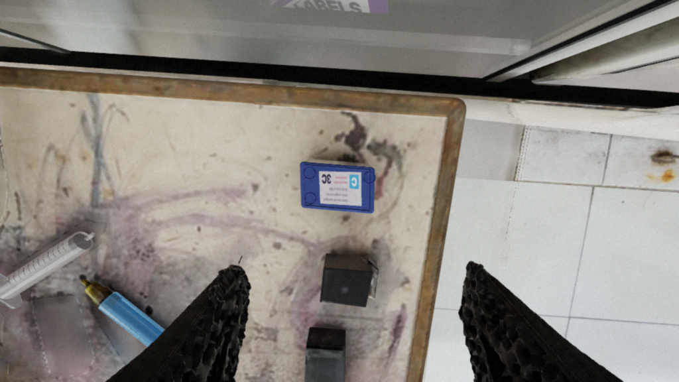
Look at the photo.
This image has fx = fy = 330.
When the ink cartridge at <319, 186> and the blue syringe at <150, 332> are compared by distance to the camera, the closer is the ink cartridge.
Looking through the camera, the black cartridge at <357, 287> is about 0.217 m away.
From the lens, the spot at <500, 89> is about 0.709 m away.
